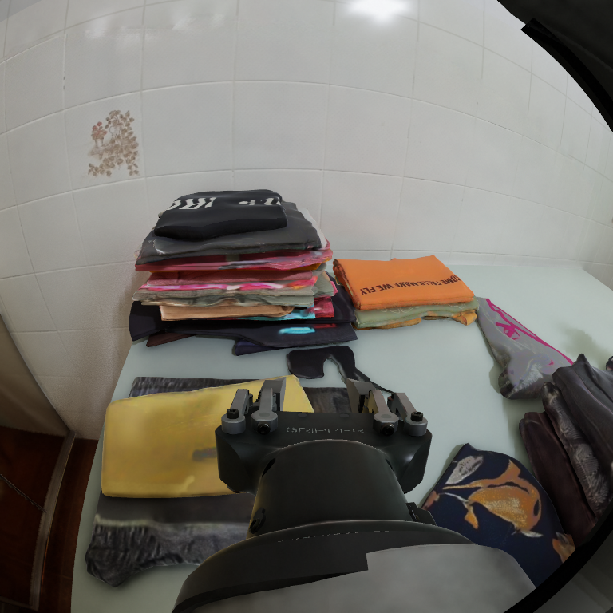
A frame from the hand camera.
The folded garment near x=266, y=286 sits 424 mm from the camera.
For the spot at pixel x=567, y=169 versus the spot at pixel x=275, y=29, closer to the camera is the spot at pixel x=275, y=29.
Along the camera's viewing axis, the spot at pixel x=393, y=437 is 112 mm out.
